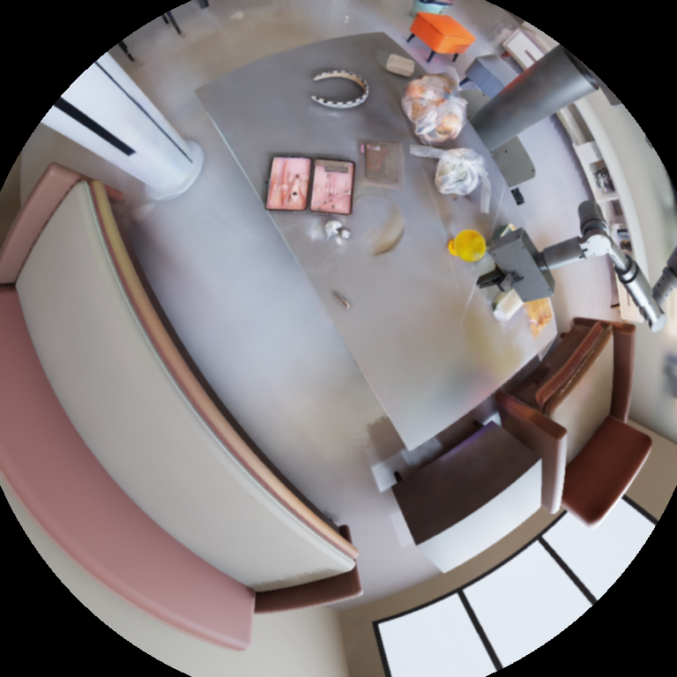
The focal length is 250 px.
Where along the depth axis is the translucent plastic packet seen at (375, 156), counting from the camera?
51.8 cm

closer to camera: the surface at (140, 316) or the pink manicure case seen at (316, 191)?
the pink manicure case seen at (316, 191)

Which would the camera see as farther away: the surface at (503, 183) or the surface at (316, 305)?
the surface at (316, 305)

Looking at this photo, what's the depth of the surface at (547, 420)?
77.5 cm

The clear plastic bag seen at (462, 179) — depth?
50.2 cm

Q: distance between the clear plastic bag seen at (462, 179) and the translucent plastic packet seen at (375, 156)?
22.8 cm

How far does the surface at (220, 94) lie from the point of view of this shot?
43.1 cm

